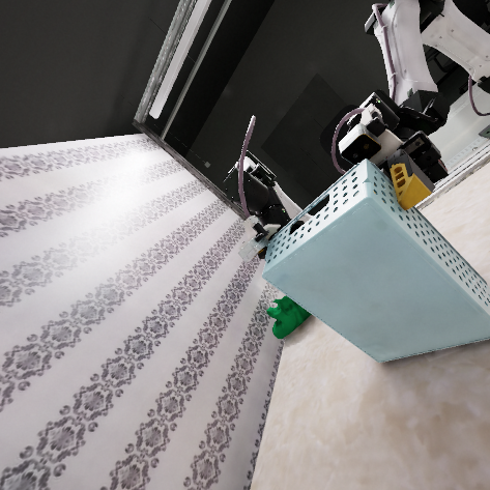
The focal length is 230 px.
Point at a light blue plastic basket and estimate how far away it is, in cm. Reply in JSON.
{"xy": [375, 280], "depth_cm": 29.7}
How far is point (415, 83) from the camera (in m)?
0.390
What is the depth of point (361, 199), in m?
0.241
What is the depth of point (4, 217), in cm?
52.4
